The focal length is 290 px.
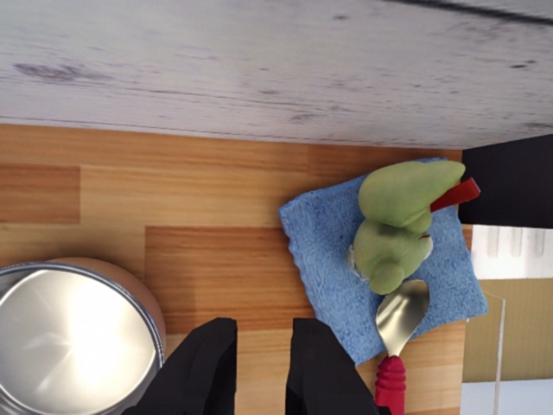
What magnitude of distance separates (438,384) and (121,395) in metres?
0.192

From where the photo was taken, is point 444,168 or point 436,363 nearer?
point 444,168

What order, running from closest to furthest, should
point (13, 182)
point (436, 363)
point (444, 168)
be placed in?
1. point (444, 168)
2. point (13, 182)
3. point (436, 363)

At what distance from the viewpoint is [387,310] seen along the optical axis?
0.169m

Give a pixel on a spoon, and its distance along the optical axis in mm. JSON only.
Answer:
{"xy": [394, 330], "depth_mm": 170}

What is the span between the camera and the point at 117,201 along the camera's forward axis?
148 millimetres

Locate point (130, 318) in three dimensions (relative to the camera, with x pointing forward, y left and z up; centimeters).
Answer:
(15.1, 7.7, -5.8)

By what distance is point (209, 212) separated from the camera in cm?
15.7

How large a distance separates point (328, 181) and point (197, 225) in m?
0.078

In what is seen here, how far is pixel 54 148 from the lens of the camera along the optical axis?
142mm

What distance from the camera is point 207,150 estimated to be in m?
0.155

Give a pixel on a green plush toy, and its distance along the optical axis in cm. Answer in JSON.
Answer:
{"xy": [396, 200], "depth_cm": 11.9}

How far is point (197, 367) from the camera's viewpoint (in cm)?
6.7

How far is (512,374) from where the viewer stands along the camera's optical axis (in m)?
0.322

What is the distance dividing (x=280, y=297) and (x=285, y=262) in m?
0.021

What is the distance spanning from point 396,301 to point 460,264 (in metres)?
0.047

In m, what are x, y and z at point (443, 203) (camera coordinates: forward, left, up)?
(0.119, -0.069, 0.002)

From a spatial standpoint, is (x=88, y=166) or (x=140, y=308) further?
(x=88, y=166)

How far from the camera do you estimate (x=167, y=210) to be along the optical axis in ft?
0.501
